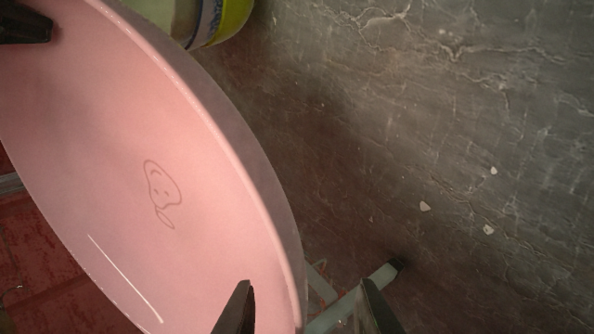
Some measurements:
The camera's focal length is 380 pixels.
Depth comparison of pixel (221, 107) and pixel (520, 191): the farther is pixel (520, 191).
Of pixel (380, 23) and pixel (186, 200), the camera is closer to pixel (186, 200).
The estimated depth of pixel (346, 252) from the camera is 38 cm.
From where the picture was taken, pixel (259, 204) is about 10 cm away.
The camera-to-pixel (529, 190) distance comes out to 23 cm.
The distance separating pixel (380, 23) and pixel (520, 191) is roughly 15 cm.
